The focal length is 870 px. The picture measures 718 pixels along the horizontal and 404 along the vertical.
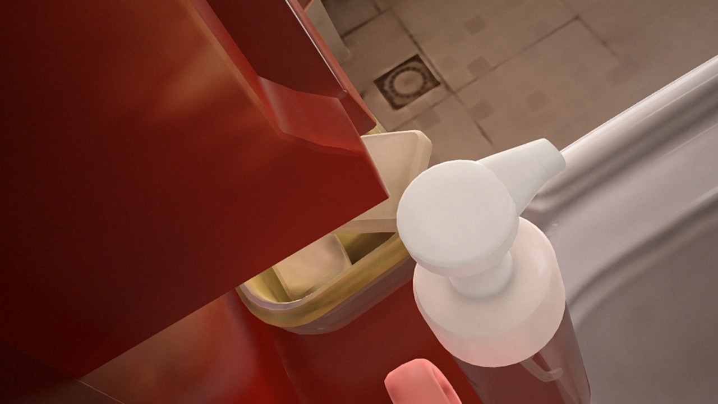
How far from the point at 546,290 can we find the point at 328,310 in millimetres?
139

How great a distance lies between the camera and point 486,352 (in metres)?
0.260

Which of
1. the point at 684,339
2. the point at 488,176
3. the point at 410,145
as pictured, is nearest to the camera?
the point at 488,176

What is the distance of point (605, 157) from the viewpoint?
703 millimetres

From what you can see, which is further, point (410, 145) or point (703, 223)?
point (703, 223)

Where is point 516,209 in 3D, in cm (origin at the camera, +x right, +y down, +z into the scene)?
(4.1, 0.2, 22.6)

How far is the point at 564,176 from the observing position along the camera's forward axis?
2.306ft

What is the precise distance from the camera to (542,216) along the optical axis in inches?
27.69

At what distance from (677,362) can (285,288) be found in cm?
45.6

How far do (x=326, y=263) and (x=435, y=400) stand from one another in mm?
139

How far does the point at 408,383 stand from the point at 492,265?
2.39 inches

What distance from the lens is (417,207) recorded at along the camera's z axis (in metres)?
0.233

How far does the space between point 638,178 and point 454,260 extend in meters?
0.522

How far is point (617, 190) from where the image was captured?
0.704 meters

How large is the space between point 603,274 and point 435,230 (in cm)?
48.4

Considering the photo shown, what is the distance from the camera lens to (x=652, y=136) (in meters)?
0.703

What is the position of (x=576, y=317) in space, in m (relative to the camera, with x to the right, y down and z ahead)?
(0.169, 0.090, 0.676)

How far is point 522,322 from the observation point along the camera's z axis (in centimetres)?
25.2

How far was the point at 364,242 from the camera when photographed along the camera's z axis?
0.412 m

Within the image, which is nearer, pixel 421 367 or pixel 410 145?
pixel 421 367

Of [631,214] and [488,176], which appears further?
[631,214]

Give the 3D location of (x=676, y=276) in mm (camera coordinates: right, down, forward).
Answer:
(254, 60, 695)

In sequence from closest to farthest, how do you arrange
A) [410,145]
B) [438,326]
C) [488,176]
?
[488,176], [438,326], [410,145]
